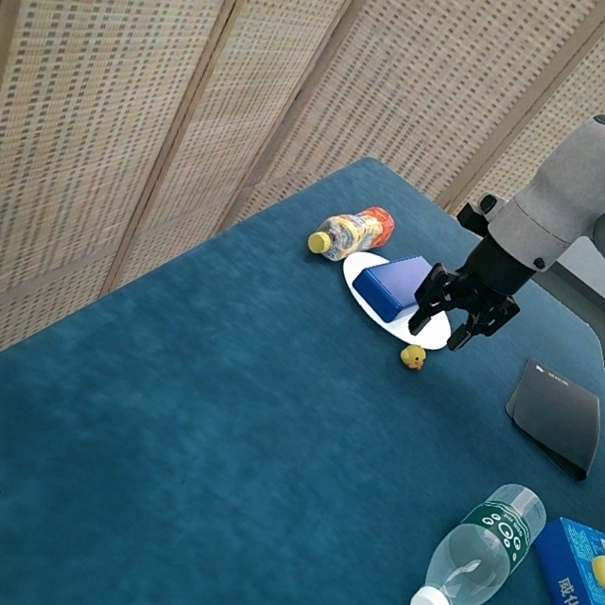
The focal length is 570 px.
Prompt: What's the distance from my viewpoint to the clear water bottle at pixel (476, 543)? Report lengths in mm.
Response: about 530 mm

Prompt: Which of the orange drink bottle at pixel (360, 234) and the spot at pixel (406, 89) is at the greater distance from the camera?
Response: the spot at pixel (406, 89)

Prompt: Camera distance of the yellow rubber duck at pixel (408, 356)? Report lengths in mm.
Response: about 789 mm

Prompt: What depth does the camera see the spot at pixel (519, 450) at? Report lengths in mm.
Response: about 799 mm

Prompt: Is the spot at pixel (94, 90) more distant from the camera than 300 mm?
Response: yes

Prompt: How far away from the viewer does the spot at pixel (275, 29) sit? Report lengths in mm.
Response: about 1161 mm

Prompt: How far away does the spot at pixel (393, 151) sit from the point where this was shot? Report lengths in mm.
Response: about 1505 mm

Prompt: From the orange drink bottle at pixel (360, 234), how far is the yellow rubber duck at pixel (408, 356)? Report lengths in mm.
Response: about 215 mm

